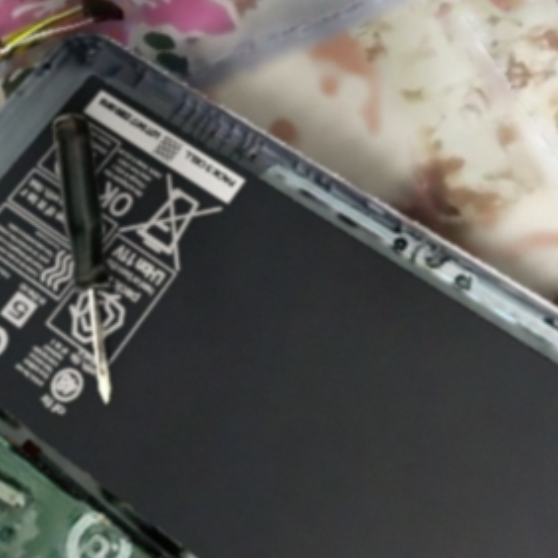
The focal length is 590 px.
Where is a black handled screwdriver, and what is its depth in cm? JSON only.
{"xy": [74, 165], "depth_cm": 16.0}
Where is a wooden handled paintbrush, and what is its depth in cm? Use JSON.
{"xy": [92, 6], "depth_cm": 21.3}
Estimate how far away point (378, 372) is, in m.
0.151
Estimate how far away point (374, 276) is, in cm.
15.9
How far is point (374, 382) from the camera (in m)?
0.151
